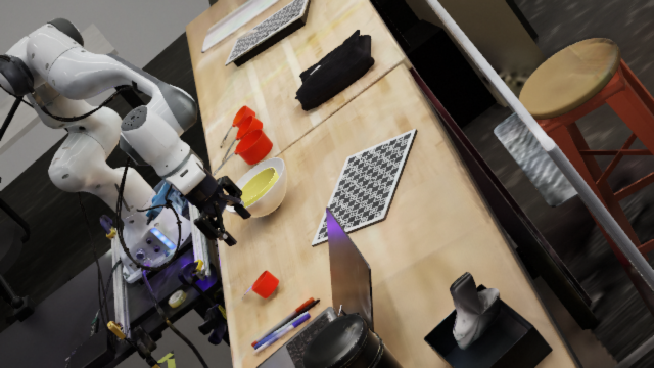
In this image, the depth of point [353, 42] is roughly 3.43 m.
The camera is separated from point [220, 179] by 2.85 m.
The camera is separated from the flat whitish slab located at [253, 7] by 4.34 m.
